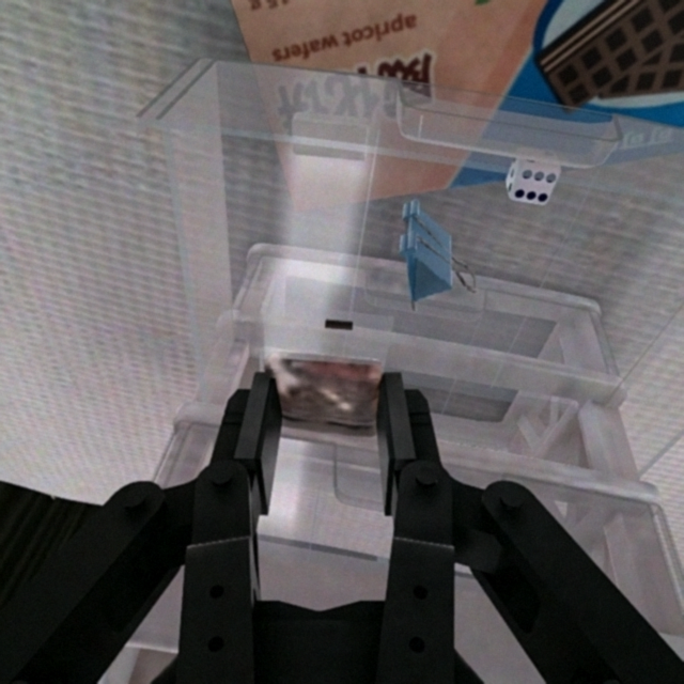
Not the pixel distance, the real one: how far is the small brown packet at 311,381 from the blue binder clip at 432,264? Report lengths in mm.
66
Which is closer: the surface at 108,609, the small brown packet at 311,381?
surface at 108,609
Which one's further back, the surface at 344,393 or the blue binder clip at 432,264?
blue binder clip at 432,264
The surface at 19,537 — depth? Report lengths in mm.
925
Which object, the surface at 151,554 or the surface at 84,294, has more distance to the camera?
surface at 84,294
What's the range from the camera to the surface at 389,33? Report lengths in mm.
185
